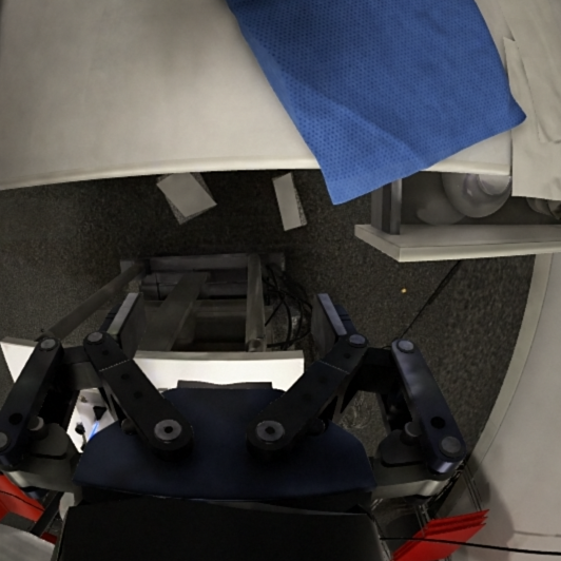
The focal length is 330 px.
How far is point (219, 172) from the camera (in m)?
1.172
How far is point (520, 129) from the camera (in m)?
0.246
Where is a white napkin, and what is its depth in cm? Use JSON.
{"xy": [543, 75], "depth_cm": 22.7}
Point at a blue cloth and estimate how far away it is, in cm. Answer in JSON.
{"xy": [344, 13], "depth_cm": 24.0}
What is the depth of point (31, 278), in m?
1.333
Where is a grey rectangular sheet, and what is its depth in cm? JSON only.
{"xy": [185, 200], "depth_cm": 120.0}
